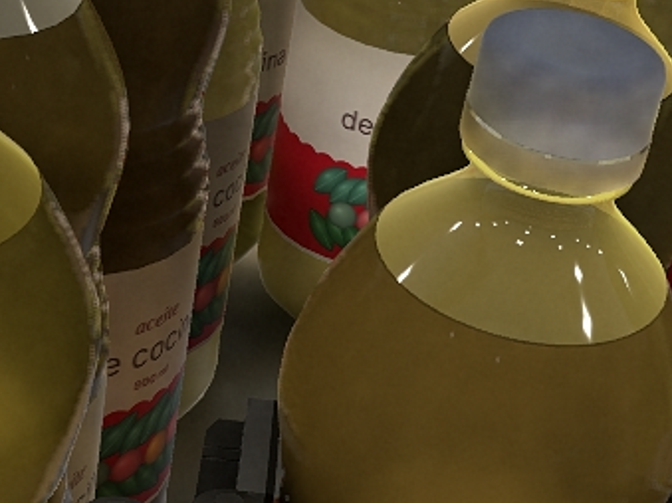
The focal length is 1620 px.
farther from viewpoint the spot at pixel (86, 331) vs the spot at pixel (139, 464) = The spot at pixel (139, 464)
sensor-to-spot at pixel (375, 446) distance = 11 inches
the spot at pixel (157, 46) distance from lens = 16 inches
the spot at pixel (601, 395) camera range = 10 inches
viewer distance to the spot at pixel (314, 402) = 11 inches
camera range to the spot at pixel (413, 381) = 10 inches
